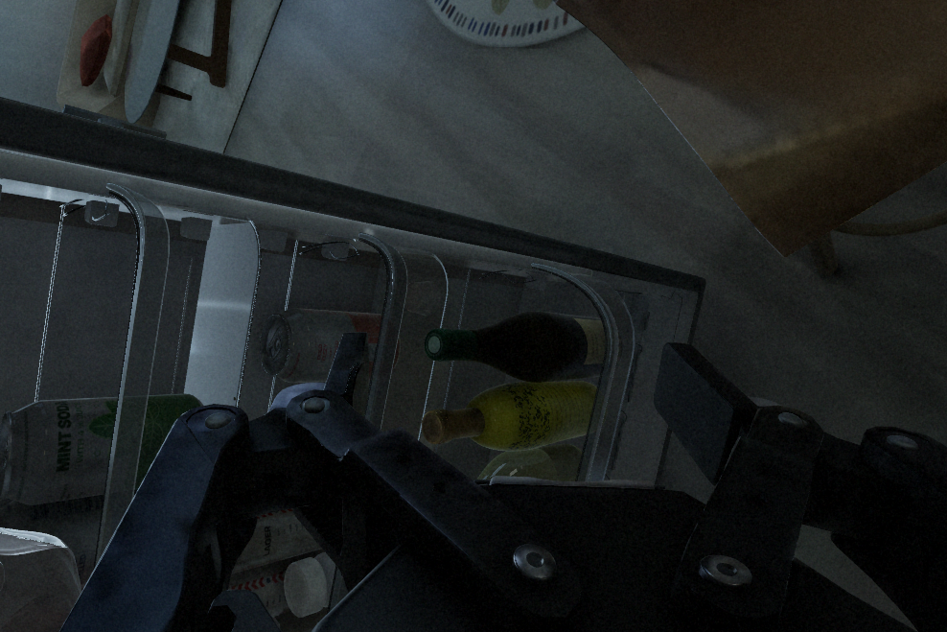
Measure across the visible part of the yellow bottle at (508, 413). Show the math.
Physical size ≈ 6.7 cm
Edge pixels: (508, 382), (510, 451)
Size in pixels = √((510 - 508)² + (451 - 382)²) = 69 px
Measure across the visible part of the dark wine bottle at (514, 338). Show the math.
Physical size ≈ 6.2 cm
Edge pixels: (514, 314), (514, 377)
Size in pixels = 377 - 314 = 63 px
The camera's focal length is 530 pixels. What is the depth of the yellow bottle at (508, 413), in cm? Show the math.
Distance = focal length · physical size / size in pixels = 530 · 6.7 / 69 = 51.5 cm
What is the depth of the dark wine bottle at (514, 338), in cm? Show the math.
Distance = focal length · physical size / size in pixels = 530 · 6.2 / 63 = 52.2 cm
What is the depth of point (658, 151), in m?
1.264
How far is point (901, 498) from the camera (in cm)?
10.2
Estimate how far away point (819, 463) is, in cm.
10.7
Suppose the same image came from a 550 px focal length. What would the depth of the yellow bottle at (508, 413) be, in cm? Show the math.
Distance = focal length · physical size / size in pixels = 550 · 6.7 / 69 = 53.4 cm
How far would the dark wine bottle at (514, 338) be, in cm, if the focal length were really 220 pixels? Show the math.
Distance = focal length · physical size / size in pixels = 220 · 6.2 / 63 = 21.7 cm
